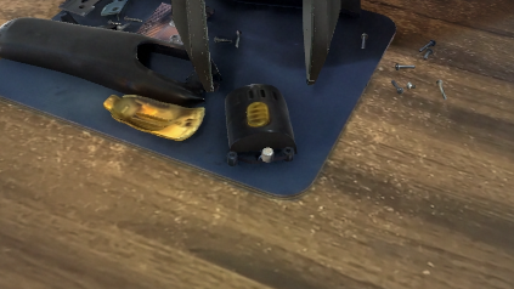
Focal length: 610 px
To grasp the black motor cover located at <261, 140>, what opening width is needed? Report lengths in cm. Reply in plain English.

The real-world width of the black motor cover located at <261, 140> is close to 3.5 cm.

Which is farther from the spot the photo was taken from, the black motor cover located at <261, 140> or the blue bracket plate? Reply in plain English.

In this photo, of the black motor cover located at <261, 140> and the blue bracket plate, the more distant one is the blue bracket plate.

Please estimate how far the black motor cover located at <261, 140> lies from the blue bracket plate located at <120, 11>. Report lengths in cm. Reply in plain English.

The Euclidean distance from the black motor cover located at <261, 140> to the blue bracket plate located at <120, 11> measures 16.6 cm.

